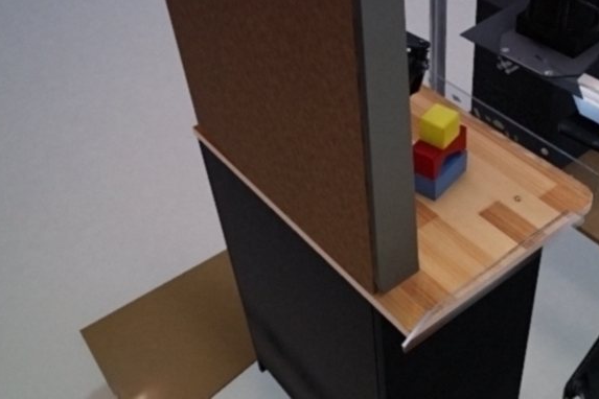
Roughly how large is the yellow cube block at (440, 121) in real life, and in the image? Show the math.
Physical size ≈ 4.0 cm
Edge pixels: (431, 145), (446, 107)
Apparent size = √((446 − 431)² + (145 − 107)²) = 41 px
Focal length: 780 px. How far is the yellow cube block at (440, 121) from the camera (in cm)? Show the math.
Depth = focal length × physical size ÷ apparent size = 780 × 4.0 ÷ 41 = 76.1 cm
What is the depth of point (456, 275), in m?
0.729
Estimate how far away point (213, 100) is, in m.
0.837
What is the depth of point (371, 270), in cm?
69.8
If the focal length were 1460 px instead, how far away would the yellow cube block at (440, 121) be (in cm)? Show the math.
Depth = focal length × physical size ÷ apparent size = 1460 × 4.0 ÷ 41 = 142.4 cm
